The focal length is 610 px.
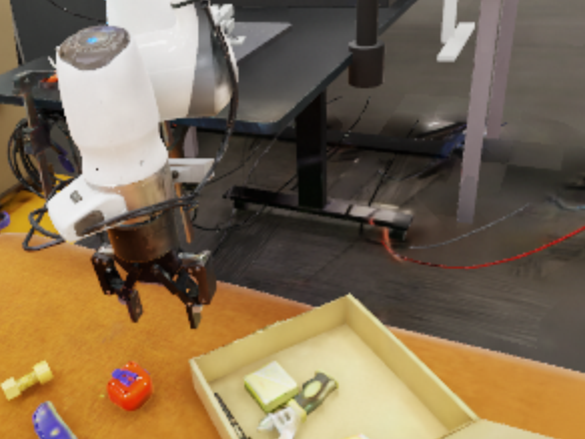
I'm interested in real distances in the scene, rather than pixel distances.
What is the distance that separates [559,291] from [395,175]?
0.72m

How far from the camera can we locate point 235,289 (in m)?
1.02

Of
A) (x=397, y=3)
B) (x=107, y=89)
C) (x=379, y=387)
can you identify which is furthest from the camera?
(x=397, y=3)

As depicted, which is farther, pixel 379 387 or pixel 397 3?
pixel 397 3

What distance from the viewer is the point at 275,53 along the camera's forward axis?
3.501 feet

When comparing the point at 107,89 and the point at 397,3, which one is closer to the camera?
the point at 107,89

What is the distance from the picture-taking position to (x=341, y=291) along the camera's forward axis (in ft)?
5.51

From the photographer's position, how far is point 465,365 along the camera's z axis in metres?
0.85

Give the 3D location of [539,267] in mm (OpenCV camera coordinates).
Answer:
(641, 124, 1754)

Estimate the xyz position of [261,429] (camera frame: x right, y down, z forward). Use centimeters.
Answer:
(-4.1, 24.9, 73.7)

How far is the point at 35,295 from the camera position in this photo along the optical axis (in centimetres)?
98.0

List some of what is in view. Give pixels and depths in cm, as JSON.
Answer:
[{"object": "pale yellow-green block", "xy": [267, 387], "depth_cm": 77.6}, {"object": "blue utility knife", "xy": [47, 415], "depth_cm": 75.2}]

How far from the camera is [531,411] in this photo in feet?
2.55

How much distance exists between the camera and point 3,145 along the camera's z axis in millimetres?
2009

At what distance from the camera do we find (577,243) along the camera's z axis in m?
1.84

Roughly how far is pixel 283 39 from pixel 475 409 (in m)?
0.71

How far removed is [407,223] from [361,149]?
636 millimetres

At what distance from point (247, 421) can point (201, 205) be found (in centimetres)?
139.8
